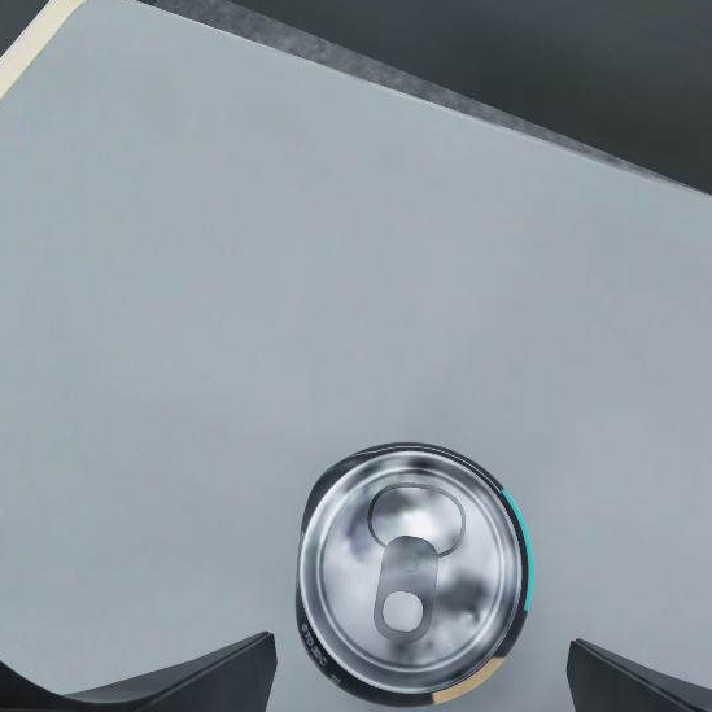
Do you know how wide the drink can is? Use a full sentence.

The width of the drink can is 5.9 centimeters.

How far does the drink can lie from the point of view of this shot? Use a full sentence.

Seen from the camera, the drink can lies at a depth of 14.0 centimeters.

